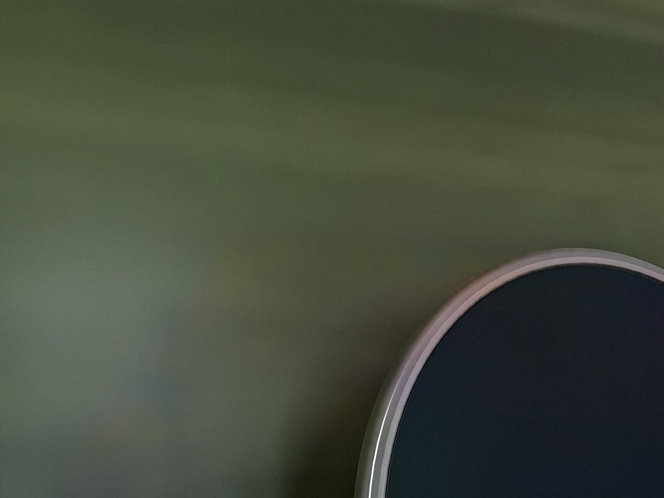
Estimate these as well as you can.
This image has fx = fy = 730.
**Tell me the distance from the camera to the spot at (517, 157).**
Approximately 0.23 m.

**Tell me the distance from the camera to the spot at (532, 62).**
Approximately 0.24 m.

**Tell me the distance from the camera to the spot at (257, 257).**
Approximately 0.19 m.

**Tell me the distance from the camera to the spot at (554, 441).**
Approximately 0.13 m.

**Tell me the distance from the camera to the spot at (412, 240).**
Approximately 0.21 m.

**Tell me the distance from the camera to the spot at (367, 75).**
Approximately 0.22 m.

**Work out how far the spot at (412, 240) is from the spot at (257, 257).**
Approximately 0.05 m.

